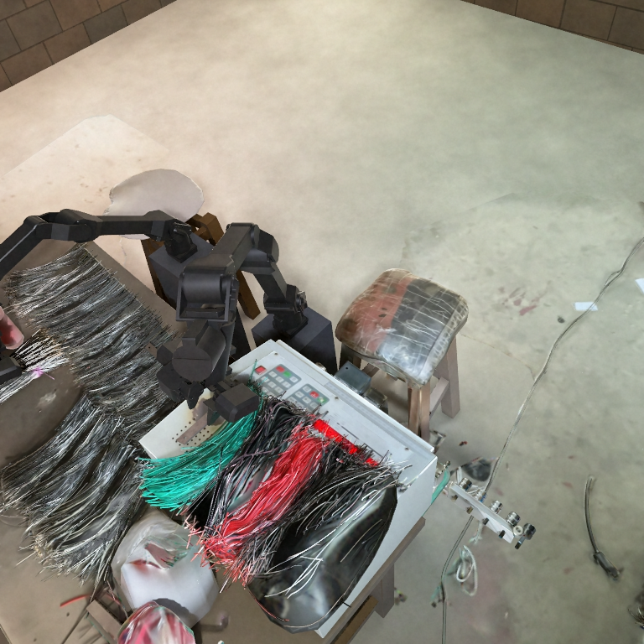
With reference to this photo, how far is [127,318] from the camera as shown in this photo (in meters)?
1.46

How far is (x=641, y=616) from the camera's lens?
1553 millimetres

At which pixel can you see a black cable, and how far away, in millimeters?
(604, 563), 1655 millimeters

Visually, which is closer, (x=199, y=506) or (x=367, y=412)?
(x=199, y=506)

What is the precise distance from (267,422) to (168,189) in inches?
50.86

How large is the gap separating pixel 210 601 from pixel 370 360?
732 mm

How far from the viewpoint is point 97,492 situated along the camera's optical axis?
45.64 inches

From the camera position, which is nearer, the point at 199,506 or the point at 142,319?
the point at 199,506

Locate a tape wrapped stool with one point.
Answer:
(399, 307)

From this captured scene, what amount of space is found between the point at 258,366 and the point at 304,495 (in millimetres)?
280

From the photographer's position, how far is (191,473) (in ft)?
2.99

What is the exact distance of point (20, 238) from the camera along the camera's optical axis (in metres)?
1.21

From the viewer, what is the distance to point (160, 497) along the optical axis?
2.940ft

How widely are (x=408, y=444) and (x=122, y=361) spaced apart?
751 millimetres

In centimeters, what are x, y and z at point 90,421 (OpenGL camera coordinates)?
(-50.4, -21.7, -127.6)

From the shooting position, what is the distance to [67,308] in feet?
4.94

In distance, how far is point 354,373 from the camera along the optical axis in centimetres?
110.5

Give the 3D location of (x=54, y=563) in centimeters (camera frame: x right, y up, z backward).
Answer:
(-50.0, -45.1, -109.3)

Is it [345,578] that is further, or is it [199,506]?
[199,506]
